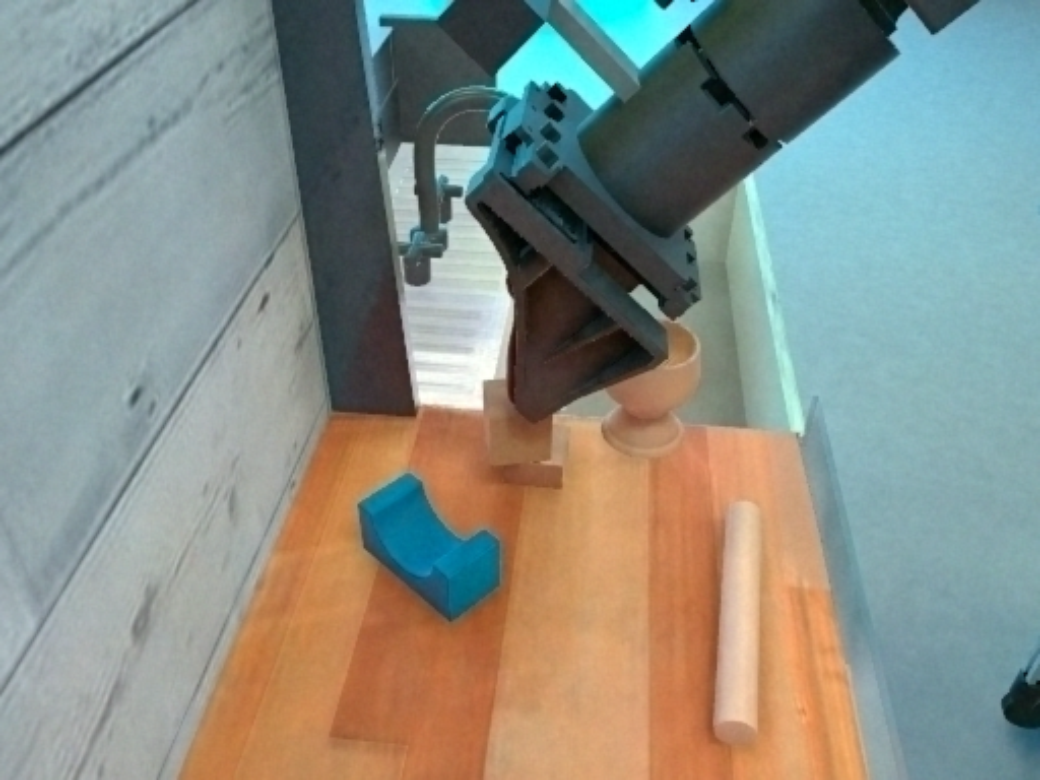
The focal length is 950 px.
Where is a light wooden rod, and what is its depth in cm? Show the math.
Pixel: (742, 720)
Opposite edges: (719, 623), (759, 624)
Size in the image = sqrt((759 - 719)^2 + (624 - 623)^2) = 40 px
True size ≈ 1.6 cm
Depth = focal length * true size / size in the image = 950 * 1.6 / 40 = 38.0 cm
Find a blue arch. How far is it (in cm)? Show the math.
Pixel: (433, 559)
Opposite edges: (373, 493), (489, 593)
Size in the image = sqrt((489 - 373)^2 + (593 - 493)^2) = 153 px
True size ≈ 6.7 cm
Depth = focal length * true size / size in the image = 950 * 6.7 / 153 = 41.6 cm
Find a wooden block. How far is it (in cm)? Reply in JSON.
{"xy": [539, 472], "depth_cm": 45.7}
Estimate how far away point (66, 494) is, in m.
0.257
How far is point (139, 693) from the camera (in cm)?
30.9
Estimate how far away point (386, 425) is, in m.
0.501
